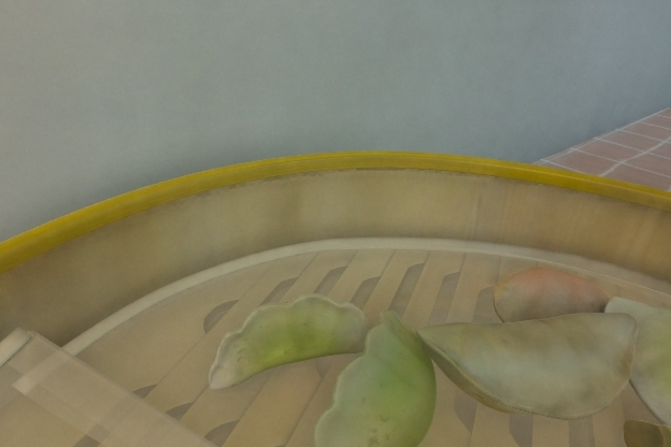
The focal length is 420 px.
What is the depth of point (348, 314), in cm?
11.7
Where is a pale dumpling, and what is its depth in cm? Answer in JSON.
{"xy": [536, 374], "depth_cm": 9.9}
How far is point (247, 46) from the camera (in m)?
0.155
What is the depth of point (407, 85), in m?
0.215
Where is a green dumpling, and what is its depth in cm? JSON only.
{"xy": [400, 412], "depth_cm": 9.2}
